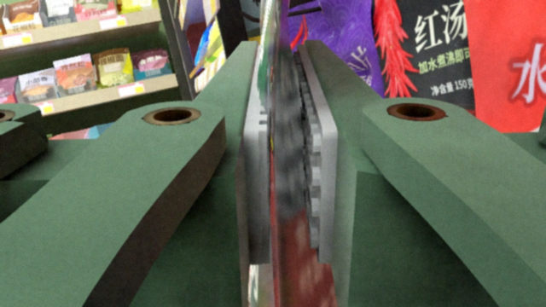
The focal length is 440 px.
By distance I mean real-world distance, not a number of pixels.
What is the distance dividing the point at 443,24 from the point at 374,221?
1.057 ft

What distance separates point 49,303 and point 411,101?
41 millimetres

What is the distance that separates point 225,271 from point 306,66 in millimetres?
56

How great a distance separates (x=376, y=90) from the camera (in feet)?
1.422

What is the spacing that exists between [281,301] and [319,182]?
0.070ft

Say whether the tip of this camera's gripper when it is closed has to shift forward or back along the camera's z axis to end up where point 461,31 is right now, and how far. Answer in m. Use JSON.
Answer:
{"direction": "forward", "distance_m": 0.191}

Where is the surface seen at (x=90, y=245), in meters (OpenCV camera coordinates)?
(-0.010, 0.005, 0.025)

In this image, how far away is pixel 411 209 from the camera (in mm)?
44

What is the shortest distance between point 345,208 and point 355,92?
25 mm

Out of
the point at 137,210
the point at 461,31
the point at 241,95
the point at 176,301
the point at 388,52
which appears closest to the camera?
the point at 137,210

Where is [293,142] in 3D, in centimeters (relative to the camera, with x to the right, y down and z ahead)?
(0.4, -0.2, 7.8)

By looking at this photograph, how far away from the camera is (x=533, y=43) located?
0.687 feet

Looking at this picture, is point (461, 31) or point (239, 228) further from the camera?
point (461, 31)

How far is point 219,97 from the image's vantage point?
0.224 feet

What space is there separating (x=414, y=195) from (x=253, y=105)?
0.037 m

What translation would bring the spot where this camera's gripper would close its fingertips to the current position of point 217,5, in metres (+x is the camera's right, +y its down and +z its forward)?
(-0.056, -0.122, 0.295)

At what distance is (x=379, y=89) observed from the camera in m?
0.431

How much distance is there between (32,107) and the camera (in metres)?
0.049

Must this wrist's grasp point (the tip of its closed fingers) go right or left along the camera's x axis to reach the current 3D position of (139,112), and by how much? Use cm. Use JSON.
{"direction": "left", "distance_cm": 1.7}

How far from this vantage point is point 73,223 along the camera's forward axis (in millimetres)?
27

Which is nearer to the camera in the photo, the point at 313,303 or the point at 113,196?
the point at 113,196

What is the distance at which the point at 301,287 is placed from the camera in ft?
0.255

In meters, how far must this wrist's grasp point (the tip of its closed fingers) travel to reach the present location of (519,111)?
0.159

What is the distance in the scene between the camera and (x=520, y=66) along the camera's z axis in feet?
0.717

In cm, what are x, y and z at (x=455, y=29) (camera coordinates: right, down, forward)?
(13.2, -9.0, 31.5)

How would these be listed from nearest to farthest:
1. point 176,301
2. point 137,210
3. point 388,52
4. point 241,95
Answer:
point 137,210
point 176,301
point 241,95
point 388,52

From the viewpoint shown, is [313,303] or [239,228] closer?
[239,228]
